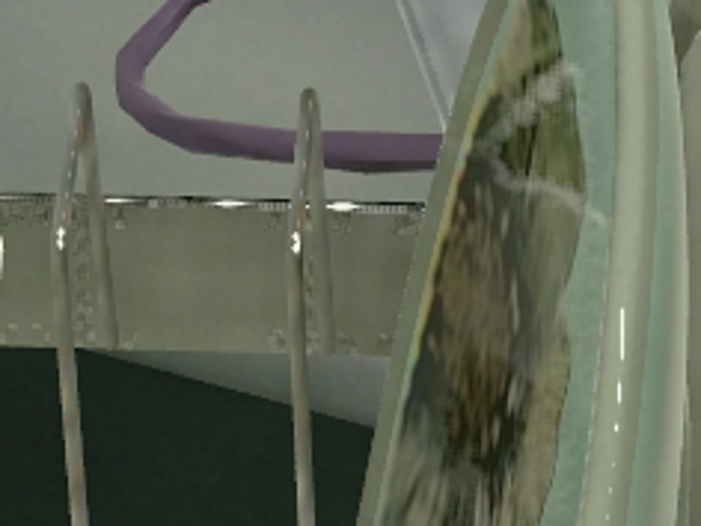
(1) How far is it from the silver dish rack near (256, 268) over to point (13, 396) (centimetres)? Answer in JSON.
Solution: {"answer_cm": 45.1}
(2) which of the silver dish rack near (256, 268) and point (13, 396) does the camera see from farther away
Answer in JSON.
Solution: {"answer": "point (13, 396)"}
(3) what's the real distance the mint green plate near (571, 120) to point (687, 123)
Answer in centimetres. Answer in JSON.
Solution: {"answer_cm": 1.4}
